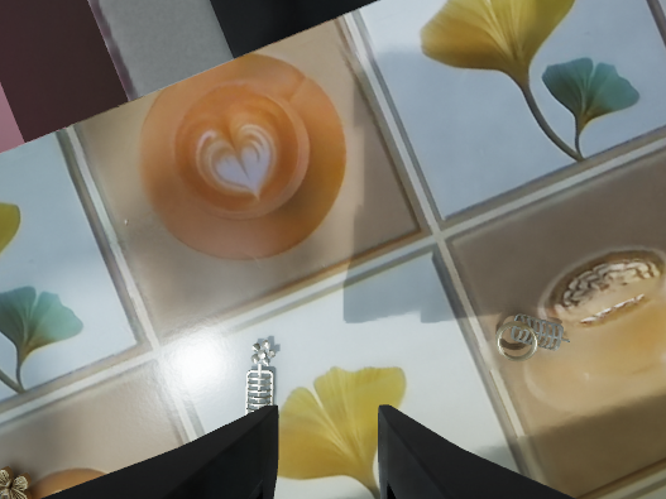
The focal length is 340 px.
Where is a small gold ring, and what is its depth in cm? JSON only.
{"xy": [517, 359], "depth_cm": 11.0}
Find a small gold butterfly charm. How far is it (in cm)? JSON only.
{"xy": [5, 473], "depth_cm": 11.2}
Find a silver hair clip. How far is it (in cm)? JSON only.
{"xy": [266, 360], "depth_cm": 11.1}
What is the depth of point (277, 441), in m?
0.073
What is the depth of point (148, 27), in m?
0.375
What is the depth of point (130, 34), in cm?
37.5
